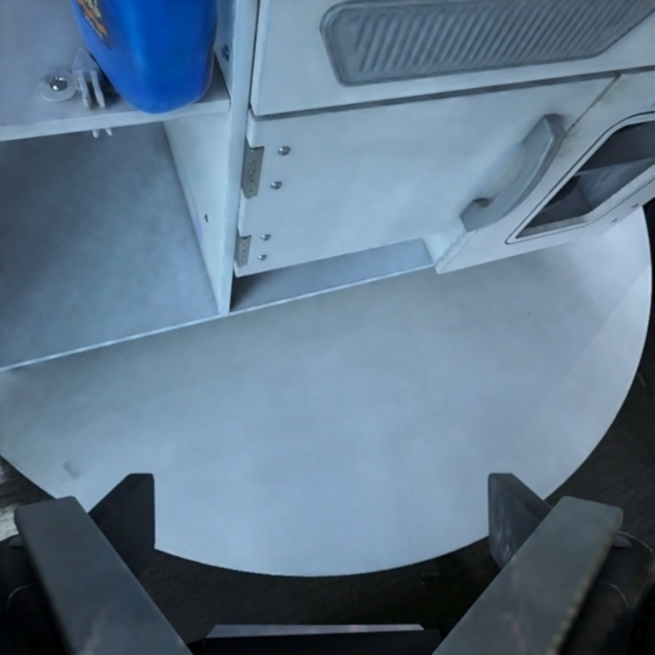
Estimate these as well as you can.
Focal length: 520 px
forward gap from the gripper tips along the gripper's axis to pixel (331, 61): 9.7 centimeters.
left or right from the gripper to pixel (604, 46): Right.
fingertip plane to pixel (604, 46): 15.9 centimeters.
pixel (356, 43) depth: 23.0 centimeters.
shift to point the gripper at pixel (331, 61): Right 0.3 centimeters, up 16.1 centimeters.
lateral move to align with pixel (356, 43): Right 1.5 centimeters.
